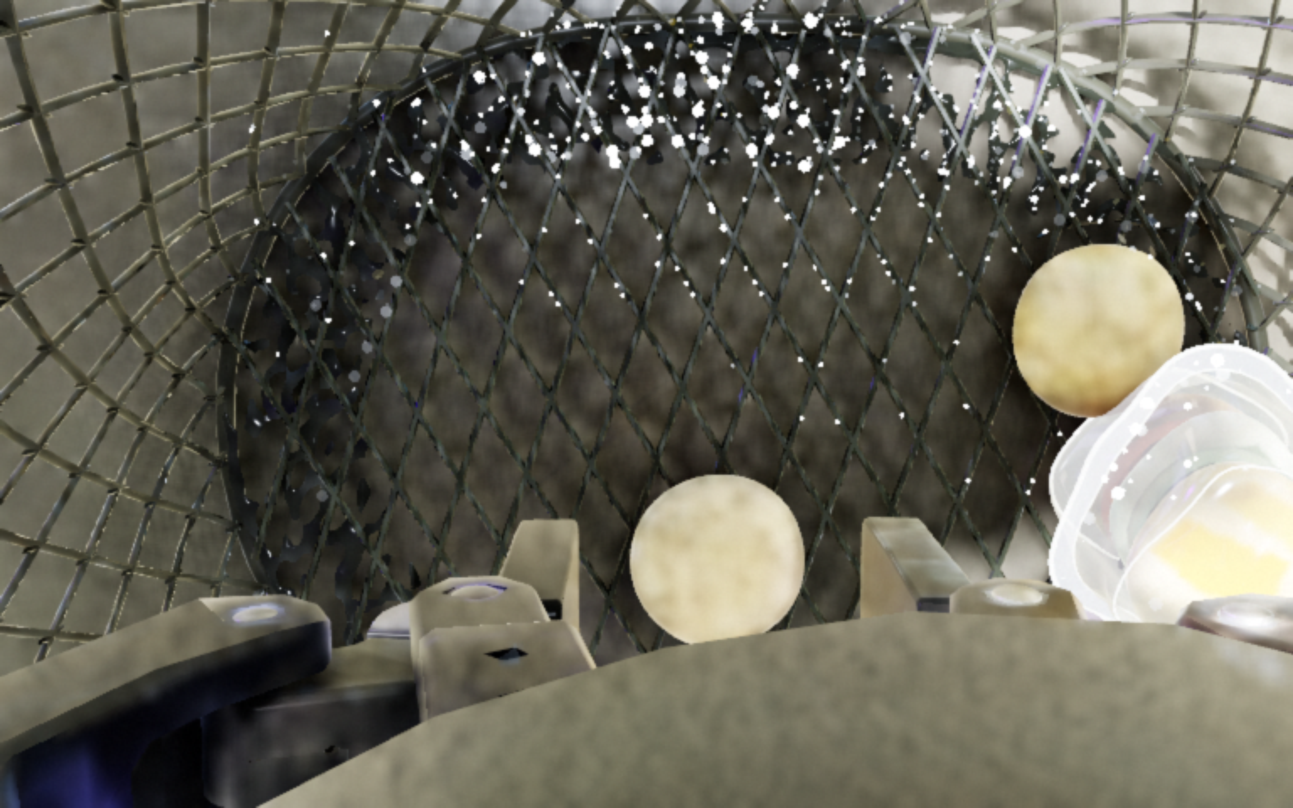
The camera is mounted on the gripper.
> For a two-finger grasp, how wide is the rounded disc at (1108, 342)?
24 millimeters
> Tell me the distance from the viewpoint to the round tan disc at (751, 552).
183 millimeters
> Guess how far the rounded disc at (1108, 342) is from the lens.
180 millimeters
